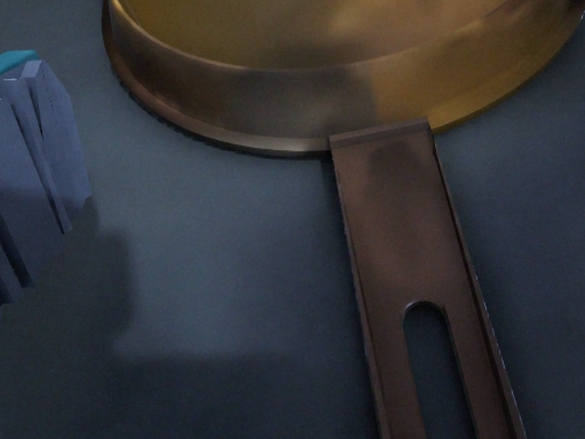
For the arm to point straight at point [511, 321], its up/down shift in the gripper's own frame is 57 millimeters down.
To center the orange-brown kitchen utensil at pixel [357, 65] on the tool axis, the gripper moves 4 millimeters right and 11 millimeters down.
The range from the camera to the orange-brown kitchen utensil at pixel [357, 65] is 133 millimeters.
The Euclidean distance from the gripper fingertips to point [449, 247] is 58 millimeters.
